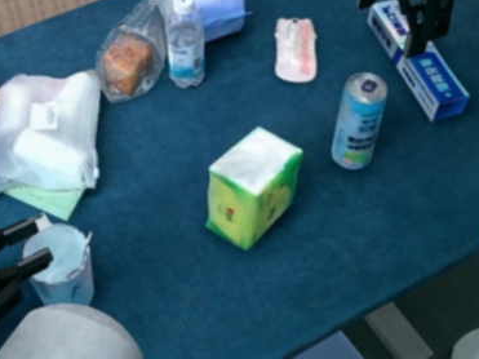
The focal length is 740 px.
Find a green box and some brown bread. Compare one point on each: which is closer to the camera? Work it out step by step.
Green box: at (244, 186), depth ~ 89.0 cm
Brown bread: at (132, 60), depth ~ 112.8 cm
Depths: 89.0 < 112.8
Closer to the camera: green box
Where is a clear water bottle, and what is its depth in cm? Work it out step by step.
Position in the image: (183, 41)
Opposite edges: (168, 47), (203, 47)
Size in pixels = 203 - 168 = 35 px
Actual size ~ 5.4 cm
Distance = focal length * actual size / size in pixels = 740 * 5.4 / 35 = 114.2 cm
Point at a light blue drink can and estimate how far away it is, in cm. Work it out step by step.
Position in the image: (350, 145)
Opposite edges: (338, 115), (379, 126)
Size in pixels = sqrt((379 - 338)**2 + (126 - 115)**2) = 42 px
Actual size ~ 5.5 cm
Distance = focal length * actual size / size in pixels = 740 * 5.5 / 42 = 96.9 cm
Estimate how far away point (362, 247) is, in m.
0.971
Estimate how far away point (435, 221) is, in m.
0.989
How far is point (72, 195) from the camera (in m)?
1.049
